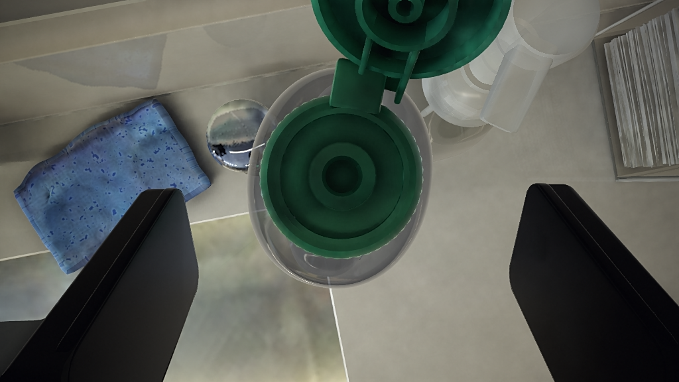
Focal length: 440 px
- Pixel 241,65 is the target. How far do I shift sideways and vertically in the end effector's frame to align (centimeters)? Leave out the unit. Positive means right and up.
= -6.1, -2.3
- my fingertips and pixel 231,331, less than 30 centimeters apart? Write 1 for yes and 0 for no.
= 0
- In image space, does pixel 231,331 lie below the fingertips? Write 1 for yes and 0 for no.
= 1
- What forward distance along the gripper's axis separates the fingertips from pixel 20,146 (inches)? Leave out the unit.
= 8.0
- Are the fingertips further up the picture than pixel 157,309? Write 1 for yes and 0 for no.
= 1
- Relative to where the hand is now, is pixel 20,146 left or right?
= left
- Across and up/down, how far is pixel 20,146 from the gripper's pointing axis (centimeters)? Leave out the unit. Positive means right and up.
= -21.6, -7.8
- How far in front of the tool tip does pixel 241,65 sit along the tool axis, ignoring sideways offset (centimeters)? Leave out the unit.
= 19.7
